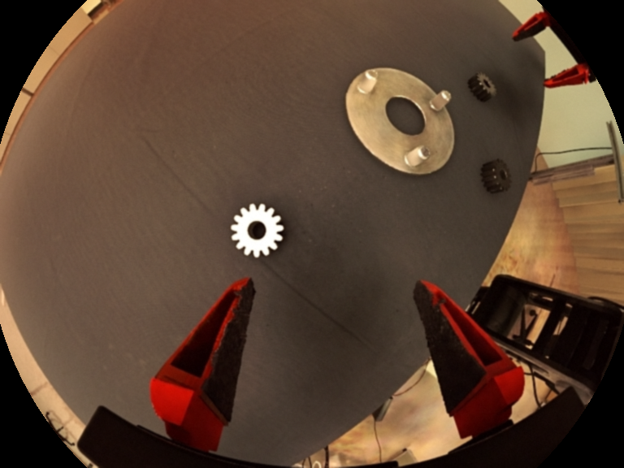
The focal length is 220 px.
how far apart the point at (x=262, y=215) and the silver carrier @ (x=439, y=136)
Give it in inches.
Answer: The distance is about 8.3 in.
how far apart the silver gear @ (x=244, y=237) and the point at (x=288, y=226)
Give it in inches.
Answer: The distance is about 1.8 in.
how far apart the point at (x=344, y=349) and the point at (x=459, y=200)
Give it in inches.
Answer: The distance is about 8.3 in.
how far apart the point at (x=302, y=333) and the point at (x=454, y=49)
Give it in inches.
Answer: The distance is about 18.6 in.
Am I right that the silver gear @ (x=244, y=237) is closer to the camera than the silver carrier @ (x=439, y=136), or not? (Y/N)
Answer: Y
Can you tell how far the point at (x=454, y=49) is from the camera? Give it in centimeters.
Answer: Looks like 22.8 cm.
